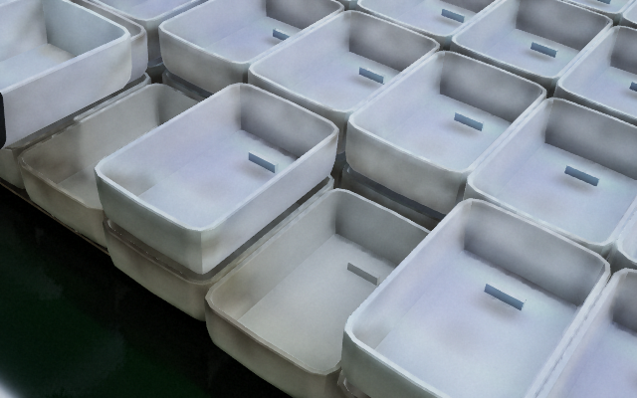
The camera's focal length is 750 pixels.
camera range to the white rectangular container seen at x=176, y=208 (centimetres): 20.3
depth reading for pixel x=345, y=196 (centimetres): 21.7
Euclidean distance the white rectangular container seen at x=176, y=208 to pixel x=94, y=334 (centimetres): 4.0
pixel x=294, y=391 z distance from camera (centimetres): 17.5
